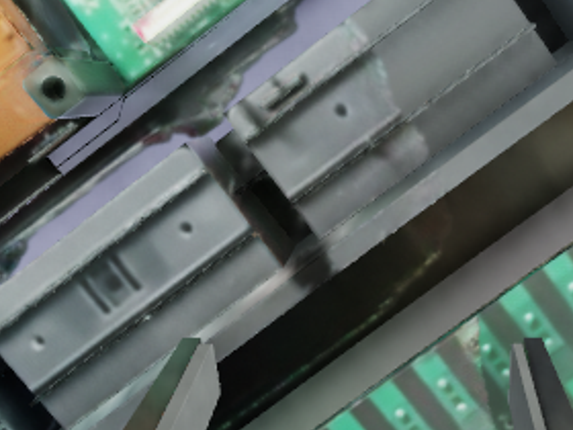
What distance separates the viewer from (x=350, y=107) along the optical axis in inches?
6.13

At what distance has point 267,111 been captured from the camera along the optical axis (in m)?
0.160

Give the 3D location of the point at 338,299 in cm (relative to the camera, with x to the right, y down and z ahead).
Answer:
(2.1, 3.0, 22.0)

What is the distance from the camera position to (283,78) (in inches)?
6.21

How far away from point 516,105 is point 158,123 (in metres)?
0.139

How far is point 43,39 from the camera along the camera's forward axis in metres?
0.218

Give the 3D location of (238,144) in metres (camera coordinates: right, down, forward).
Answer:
(-0.012, -0.021, 0.185)

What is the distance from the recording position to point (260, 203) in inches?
7.36

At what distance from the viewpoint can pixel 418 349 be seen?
0.559 feet

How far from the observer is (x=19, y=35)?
0.214 metres

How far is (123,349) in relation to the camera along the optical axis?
0.581 ft

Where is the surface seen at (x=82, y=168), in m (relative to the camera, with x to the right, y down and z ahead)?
(-0.071, -0.018, 0.244)

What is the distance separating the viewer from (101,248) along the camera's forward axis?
170 millimetres
